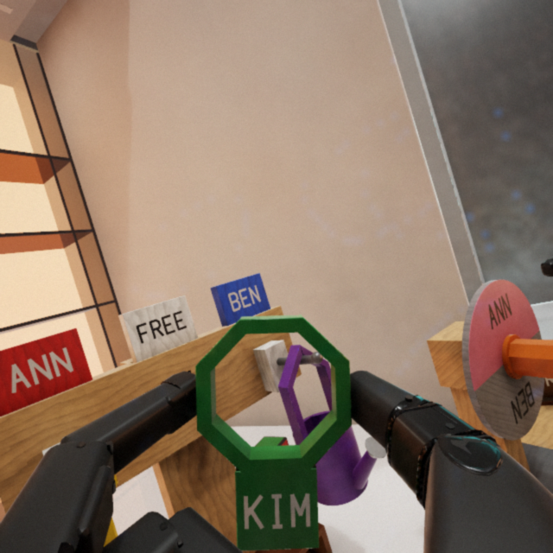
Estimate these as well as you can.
deeper of the spot at (312,148) and the spot at (509,89) - The spot at (509,89).
the spot at (427,2) observed depth - 109.0 cm.
the free plate located at (141,333) camera distance - 21.8 cm.
the spot at (423,46) depth from viewpoint - 111.2 cm.
sensor-to-green octagonal ring located at (260,491) distance - 12.3 cm.
distant one of the spot at (40,37), the spot at (517,393) - The spot at (40,37).
lens-to-disc located at (484,326) distance - 23.5 cm.
